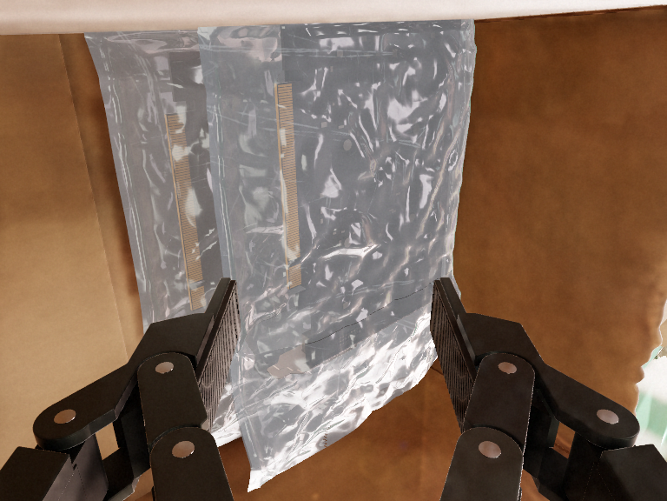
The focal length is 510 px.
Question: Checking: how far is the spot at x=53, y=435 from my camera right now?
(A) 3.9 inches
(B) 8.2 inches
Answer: (A) 3.9 inches

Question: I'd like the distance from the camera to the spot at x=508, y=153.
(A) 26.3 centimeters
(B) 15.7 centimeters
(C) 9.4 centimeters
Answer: (A) 26.3 centimeters

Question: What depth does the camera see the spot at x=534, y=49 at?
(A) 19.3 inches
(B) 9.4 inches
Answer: (B) 9.4 inches

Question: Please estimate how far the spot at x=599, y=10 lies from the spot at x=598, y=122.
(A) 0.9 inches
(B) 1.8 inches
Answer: (B) 1.8 inches

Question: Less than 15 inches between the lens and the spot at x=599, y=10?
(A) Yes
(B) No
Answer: (A) Yes

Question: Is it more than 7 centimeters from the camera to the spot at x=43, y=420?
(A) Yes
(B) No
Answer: (A) Yes

